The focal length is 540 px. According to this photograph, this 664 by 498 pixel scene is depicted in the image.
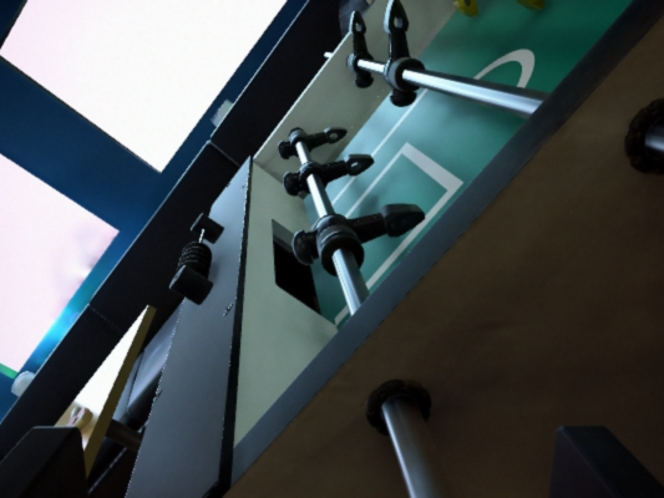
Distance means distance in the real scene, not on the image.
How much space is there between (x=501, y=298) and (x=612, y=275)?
0.153 feet

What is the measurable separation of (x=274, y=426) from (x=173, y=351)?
265 millimetres

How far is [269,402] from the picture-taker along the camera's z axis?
0.328m

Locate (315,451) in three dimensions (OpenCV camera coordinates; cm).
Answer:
(-0.7, 9.1, 24.1)

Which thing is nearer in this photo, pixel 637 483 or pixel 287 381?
pixel 637 483

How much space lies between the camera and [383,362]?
228 mm

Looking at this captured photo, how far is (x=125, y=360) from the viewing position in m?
1.416

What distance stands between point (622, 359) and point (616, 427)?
0.125ft

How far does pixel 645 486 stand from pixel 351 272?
0.939 ft

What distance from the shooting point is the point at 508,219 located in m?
0.211

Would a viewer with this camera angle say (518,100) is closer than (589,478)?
No

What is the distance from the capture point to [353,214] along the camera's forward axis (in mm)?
678

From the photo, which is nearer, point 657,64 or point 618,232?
point 657,64

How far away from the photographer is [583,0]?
1.673 ft

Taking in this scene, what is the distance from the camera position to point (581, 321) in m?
0.233

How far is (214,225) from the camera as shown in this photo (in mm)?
657

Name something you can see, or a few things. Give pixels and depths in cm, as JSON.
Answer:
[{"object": "foosball rod", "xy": [327, 243], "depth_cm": 39.4}, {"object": "black score counter", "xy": [194, 283], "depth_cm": 50.0}]

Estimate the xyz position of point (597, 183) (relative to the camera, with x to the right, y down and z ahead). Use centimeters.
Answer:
(10.1, -2.5, 21.0)
